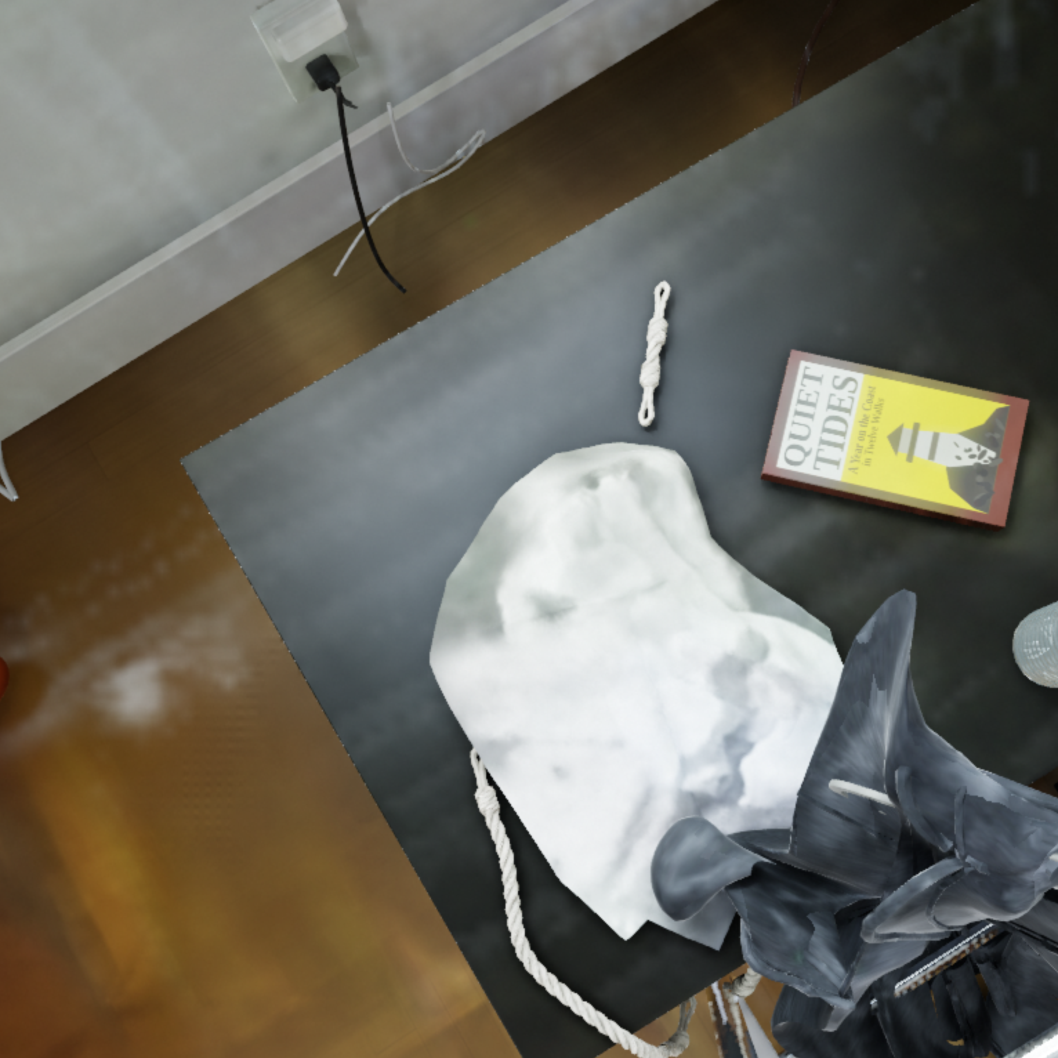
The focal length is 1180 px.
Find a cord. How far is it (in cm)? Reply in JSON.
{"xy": [511, 890], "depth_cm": 87.6}
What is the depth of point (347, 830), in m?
1.34
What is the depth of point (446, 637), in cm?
86.5
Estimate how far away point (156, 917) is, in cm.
133.4
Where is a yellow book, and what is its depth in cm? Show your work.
Position in the image: (890, 415)
Edges: (775, 415), (1016, 466)
Size in the image = sqrt((1016 - 775)^2 + (466 - 415)^2) = 246 px
True size: about 19.0 cm
Depth = focal length * true size / size in the image = 1180 * 19.0 / 246 = 91.1 cm
